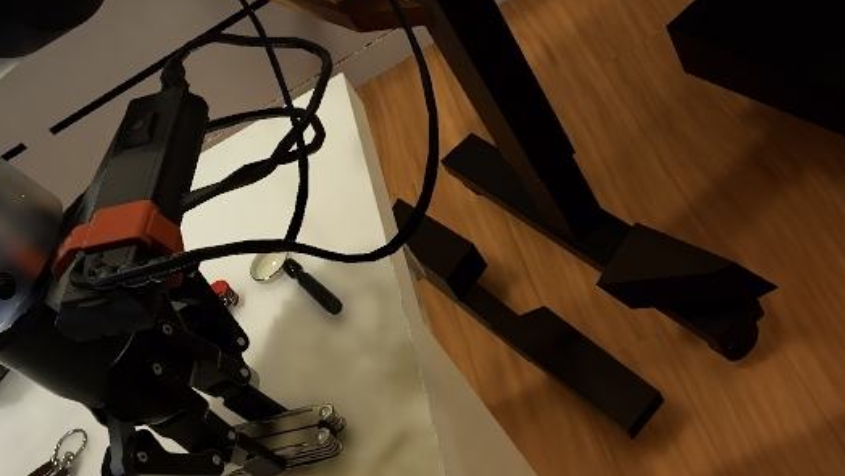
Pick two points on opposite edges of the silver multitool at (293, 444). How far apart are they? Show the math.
True size ≈ 3.2 cm
Opposite edges: (286, 411), (299, 466)
Size in the image = √((299 - 286)² + (466 - 411)²) = 57 px
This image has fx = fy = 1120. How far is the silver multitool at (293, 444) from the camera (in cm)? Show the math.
Distance from the camera = focal length · true size / size in the image = 1120 · 3.2 / 57 = 62.9 cm
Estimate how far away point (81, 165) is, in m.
2.250
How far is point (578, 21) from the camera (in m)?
2.005
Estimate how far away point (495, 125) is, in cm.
141.8
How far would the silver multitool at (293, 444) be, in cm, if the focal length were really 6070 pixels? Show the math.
Distance from the camera = focal length · true size / size in the image = 6070 · 3.2 / 57 = 340.8 cm
